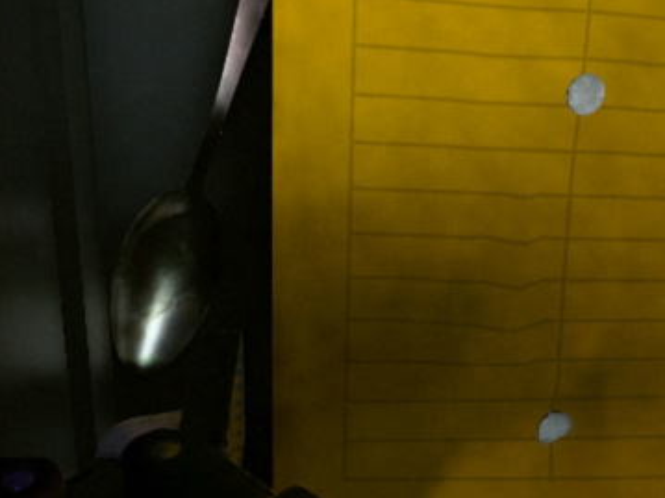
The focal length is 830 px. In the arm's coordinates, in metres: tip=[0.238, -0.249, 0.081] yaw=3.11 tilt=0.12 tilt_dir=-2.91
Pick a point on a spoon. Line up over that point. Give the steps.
Spoon: at (160, 286)
Where the gripper would land: (437, 328)
Gap right in the image ≈ -0.063 m
Gap up in the image ≈ -0.023 m, ignoring height (the point only appears above the landing spot because of the viewpoint)
Image right, in the arm's axes = (cos(yaw), sin(yaw)) = (cos(3.11), sin(3.11)) = (-1.000, 0.032)
Image up, in the arm's axes = (-sin(yaw), cos(yaw)) = (-0.032, -1.000)
Move = gap right * image right + gap up * image up = -0.063 * (-1.000, 0.032) + (-0.023) * (-0.032, -1.000) = (0.064, 0.021) m
New position = tip + move = (0.238, -0.249) + (0.064, 0.021) = (0.302, -0.228) m
Distance to move = sqrt(0.064^2 + 0.021^2) = 0.067 m
Lined up to begin with (within 0.02 m)? 0.067 >= 0.02, so no
